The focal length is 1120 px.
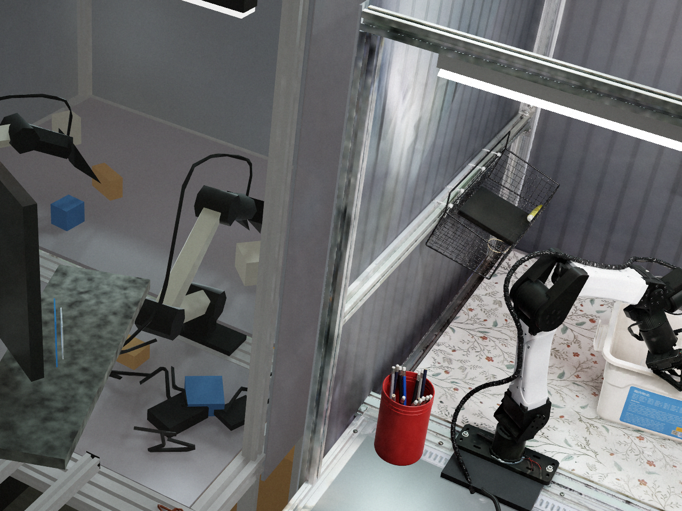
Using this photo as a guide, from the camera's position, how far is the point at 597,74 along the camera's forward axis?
4.885 ft

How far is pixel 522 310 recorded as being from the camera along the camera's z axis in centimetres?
198.4

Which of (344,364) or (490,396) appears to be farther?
(490,396)

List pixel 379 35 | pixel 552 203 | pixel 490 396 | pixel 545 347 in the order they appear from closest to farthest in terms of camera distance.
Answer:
pixel 379 35, pixel 545 347, pixel 490 396, pixel 552 203

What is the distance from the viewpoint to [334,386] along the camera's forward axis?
2085 mm

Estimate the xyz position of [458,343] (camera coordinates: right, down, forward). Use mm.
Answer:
(264, 197, 2506)

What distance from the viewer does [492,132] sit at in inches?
98.88

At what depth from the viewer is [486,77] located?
1.57 metres

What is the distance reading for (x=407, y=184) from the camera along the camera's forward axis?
206.2cm

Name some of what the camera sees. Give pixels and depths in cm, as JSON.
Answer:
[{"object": "black wire basket", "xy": [545, 205], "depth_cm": 248.8}, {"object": "black rectangular slab", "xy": [497, 217], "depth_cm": 240.9}]

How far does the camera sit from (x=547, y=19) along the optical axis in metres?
2.54

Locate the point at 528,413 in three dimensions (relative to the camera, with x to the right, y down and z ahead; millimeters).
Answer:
(351, 297, 2091)

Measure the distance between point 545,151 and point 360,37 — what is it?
4.050 ft

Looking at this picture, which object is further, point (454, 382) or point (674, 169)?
point (674, 169)

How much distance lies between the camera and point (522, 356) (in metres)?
2.04

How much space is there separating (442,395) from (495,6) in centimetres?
80.3

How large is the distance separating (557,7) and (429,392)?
99.5cm

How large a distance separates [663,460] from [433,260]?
633 millimetres
